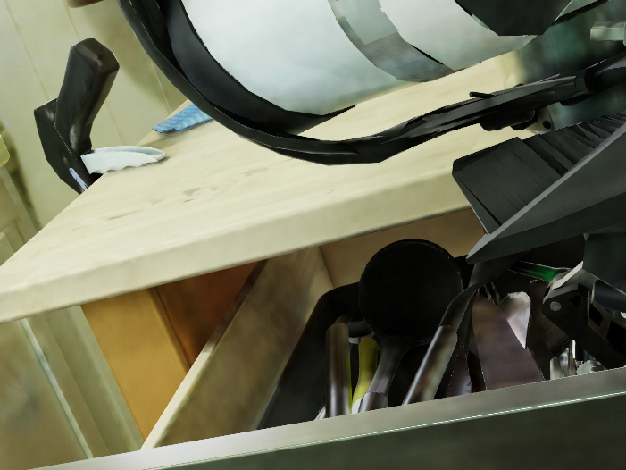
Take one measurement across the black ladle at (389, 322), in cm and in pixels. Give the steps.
Physical size ~ 6.1 cm
Endpoints: (358, 303), (423, 344)
Apparent size = sqrt((423 - 358)**2 + (344 - 303)**2) = 77 px
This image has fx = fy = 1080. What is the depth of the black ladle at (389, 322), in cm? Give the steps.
Distance = focal length * physical size / apparent size = 1080 * 6.1 / 77 = 85.6 cm
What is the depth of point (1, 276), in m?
0.783
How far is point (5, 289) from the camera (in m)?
0.758
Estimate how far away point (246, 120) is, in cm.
45.2
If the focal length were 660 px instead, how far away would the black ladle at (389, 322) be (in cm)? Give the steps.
Distance = focal length * physical size / apparent size = 660 * 6.1 / 77 = 52.3 cm
